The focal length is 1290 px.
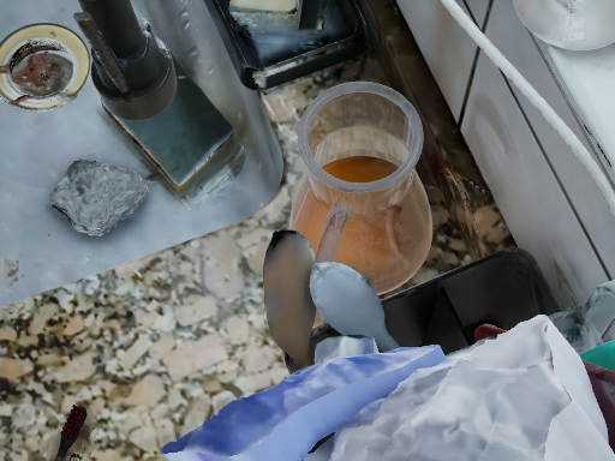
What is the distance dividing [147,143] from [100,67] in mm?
384

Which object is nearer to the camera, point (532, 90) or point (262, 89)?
point (532, 90)

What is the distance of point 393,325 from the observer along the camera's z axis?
87.8cm

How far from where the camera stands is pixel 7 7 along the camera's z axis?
3.997 ft

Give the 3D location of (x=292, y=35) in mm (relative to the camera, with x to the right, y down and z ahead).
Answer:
(-12, -159, 1050)

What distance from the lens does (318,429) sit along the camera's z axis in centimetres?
56.2

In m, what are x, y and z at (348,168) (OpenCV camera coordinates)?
(0.031, -0.046, 0.950)

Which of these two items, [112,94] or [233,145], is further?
[233,145]

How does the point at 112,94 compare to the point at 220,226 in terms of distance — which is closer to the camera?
the point at 112,94

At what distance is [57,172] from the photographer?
1149mm

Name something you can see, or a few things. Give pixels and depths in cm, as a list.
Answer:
- metal spoon [348,312]: 80.8 cm
- brown spoon [281,251]: 75.9 cm
- orange juice jug [341,143]: 92.1 cm
- black sink faucet [126,84]: 75.5 cm
- black soap dish [255,65]: 103.9 cm
- white hose [608,196]: 70.6 cm

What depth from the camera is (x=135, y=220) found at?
3.704 feet

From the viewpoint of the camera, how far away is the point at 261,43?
3.434ft

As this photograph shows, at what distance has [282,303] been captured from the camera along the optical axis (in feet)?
2.568

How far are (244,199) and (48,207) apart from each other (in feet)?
0.567

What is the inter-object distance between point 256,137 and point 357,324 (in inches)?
13.88

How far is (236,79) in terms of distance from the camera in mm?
1143

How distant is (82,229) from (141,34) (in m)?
0.390
